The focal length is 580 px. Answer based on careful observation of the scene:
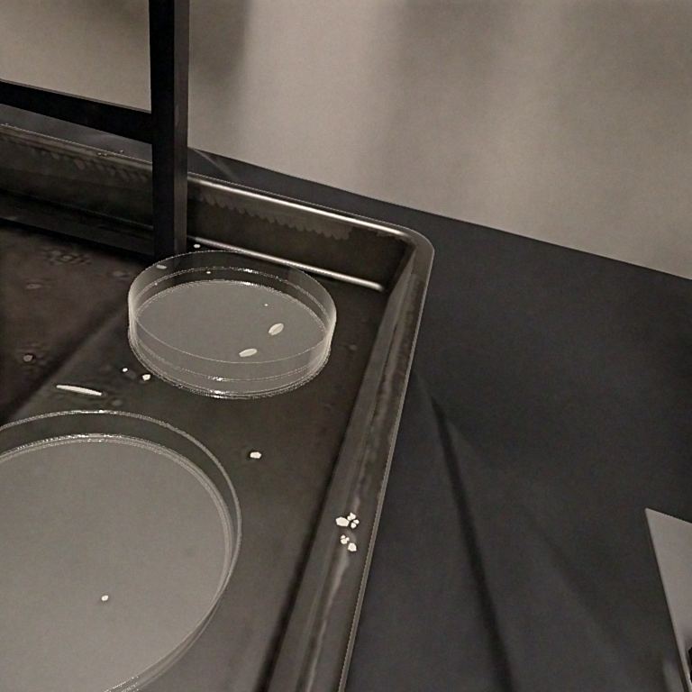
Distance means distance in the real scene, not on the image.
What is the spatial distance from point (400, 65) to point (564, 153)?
13.1 centimetres

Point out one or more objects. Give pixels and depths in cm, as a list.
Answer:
- black low rack [170,184]: 27.8 cm
- clear petri dish [213,334]: 26.1 cm

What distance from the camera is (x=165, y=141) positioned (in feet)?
0.876

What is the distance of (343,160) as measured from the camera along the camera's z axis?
444 mm

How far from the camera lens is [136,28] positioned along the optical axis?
0.421 m

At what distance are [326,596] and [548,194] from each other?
371 millimetres

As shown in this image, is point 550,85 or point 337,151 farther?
point 337,151

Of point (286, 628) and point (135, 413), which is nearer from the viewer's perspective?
point (286, 628)

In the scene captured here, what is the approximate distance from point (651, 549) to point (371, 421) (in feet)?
0.395

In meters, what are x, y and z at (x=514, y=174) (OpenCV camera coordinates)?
(0.123, -0.126, 0.424)

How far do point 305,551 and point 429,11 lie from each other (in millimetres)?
352

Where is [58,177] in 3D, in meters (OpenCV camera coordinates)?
(-0.164, -0.096, 0.329)

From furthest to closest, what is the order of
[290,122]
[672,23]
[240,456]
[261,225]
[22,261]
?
[290,122], [672,23], [261,225], [22,261], [240,456]

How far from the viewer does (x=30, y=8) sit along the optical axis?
42.9 centimetres

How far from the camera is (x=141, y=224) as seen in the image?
33.2cm

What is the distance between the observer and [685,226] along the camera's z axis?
42.0 centimetres

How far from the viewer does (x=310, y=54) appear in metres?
0.407

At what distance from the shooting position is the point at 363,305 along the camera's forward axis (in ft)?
1.015
